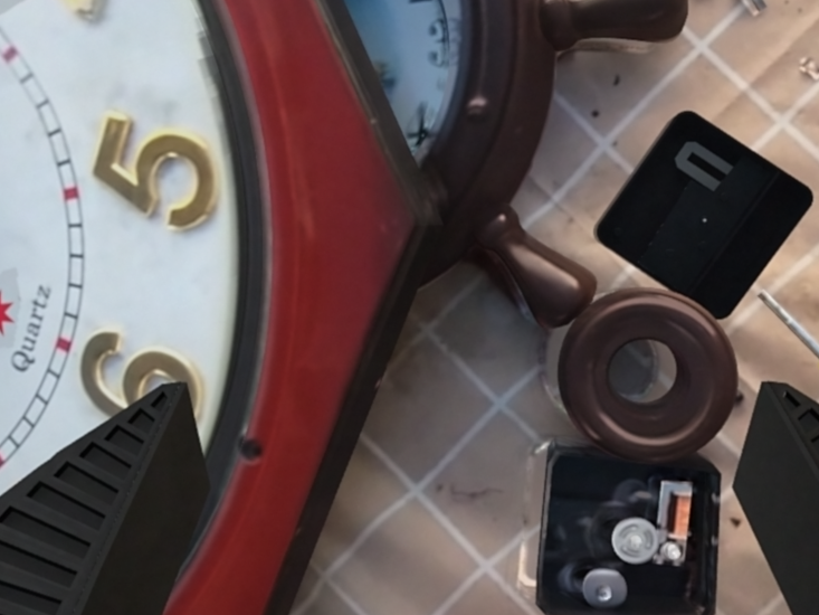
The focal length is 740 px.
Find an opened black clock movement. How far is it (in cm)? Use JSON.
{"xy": [654, 516], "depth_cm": 27.4}
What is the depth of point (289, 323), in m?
0.22
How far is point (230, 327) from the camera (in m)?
0.23
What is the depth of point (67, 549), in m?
0.10
